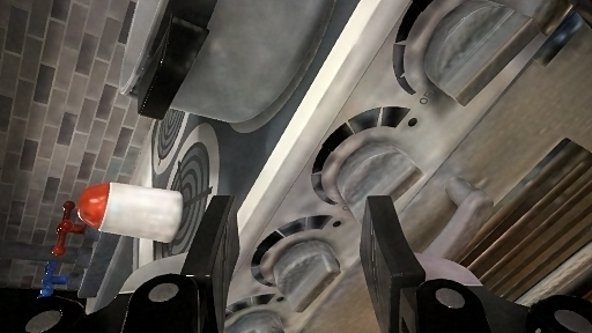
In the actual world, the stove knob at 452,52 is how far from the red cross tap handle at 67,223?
39.7 centimeters

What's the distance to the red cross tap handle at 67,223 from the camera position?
38.6 centimeters

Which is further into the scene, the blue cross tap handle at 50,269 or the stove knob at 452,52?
the blue cross tap handle

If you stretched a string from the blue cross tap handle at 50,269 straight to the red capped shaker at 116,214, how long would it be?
29.9 centimeters

